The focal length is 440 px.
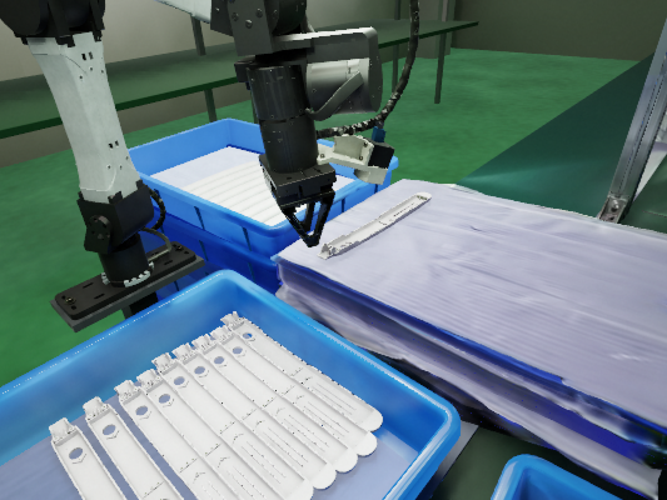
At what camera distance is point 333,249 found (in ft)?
1.951

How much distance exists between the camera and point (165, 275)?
0.675 meters

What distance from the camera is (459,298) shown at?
52.5 cm

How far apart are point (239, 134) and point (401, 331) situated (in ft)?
2.825

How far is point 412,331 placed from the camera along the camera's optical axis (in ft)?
1.639

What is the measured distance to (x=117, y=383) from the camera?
527 millimetres

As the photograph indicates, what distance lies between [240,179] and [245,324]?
0.466 meters

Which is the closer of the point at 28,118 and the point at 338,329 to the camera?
the point at 338,329

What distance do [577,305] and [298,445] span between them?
34.6 centimetres

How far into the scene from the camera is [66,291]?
2.069ft

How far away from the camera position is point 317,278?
22.75 inches

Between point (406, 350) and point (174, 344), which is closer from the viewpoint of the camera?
point (406, 350)

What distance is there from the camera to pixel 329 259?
60.9 cm

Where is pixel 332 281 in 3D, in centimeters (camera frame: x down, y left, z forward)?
(4.1, 0.2, 56.9)

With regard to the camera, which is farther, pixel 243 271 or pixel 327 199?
pixel 243 271

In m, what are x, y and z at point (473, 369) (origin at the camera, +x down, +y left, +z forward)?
(0.125, -0.146, 0.463)

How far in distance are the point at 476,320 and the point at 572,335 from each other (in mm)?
95
